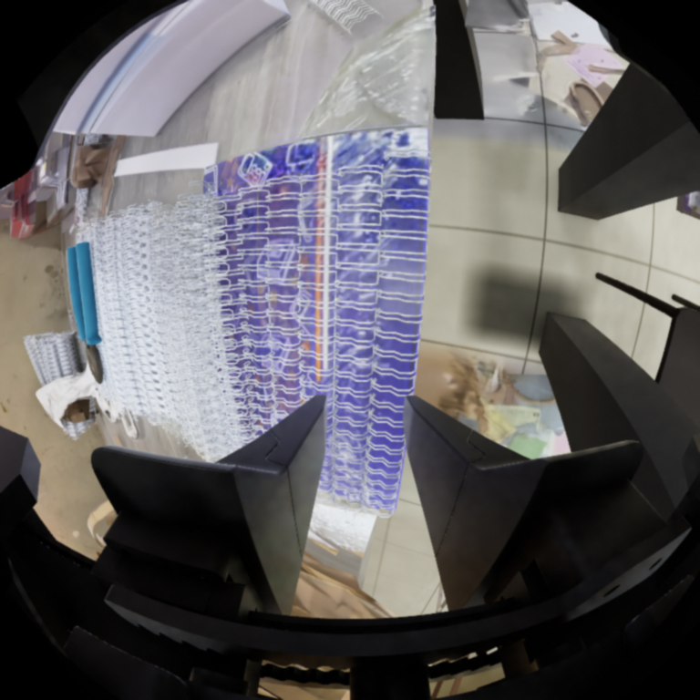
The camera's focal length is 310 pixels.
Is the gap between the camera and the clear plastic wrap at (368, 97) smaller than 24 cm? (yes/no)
Yes
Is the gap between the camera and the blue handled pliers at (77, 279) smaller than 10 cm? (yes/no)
No
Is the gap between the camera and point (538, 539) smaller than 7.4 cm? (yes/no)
Yes
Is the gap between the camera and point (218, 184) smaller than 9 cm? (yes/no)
No
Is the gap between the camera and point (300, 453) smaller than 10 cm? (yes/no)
Yes
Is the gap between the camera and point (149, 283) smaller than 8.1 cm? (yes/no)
No
